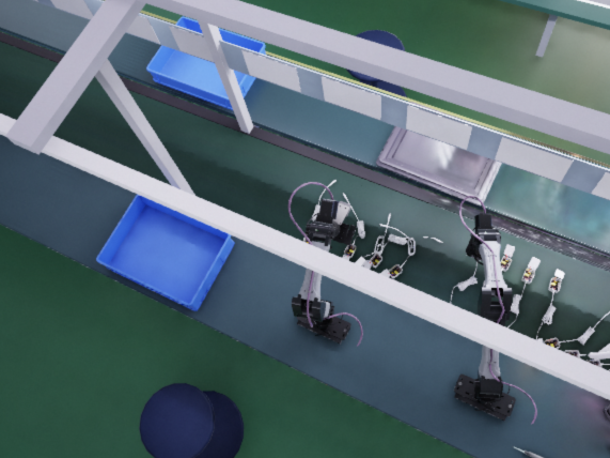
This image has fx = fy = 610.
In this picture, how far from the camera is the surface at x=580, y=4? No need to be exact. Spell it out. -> Two hundred seventy-one centimetres
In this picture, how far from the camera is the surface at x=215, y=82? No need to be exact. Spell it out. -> Two hundred seventy-eight centimetres
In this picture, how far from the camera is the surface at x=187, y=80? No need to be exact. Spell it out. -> Two hundred eighty-one centimetres
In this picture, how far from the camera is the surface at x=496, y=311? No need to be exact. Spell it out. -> One hundred ninety-two centimetres
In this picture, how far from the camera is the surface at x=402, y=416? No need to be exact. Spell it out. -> Two hundred fifteen centimetres
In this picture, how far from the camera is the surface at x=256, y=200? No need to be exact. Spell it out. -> Two hundred fifty-five centimetres
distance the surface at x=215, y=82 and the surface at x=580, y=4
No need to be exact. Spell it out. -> One hundred sixty-eight centimetres
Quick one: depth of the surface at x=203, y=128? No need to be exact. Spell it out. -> Two hundred seventy-two centimetres
